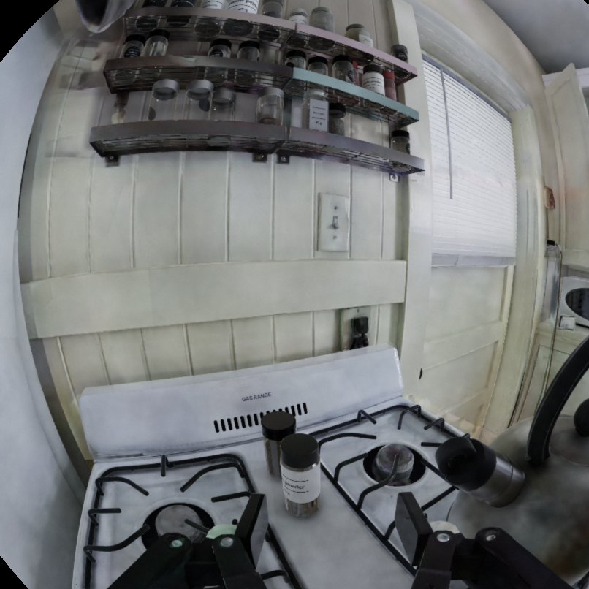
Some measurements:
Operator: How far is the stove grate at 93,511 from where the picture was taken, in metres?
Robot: 0.197 metres.
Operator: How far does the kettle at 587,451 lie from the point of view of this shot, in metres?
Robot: 0.097 metres.
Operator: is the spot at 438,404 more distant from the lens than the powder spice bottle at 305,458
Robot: Yep.
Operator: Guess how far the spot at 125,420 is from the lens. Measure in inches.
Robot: 13.7 inches.
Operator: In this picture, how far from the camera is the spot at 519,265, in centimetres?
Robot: 104.9 centimetres.
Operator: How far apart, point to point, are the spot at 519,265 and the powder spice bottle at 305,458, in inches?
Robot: 54.7 inches.
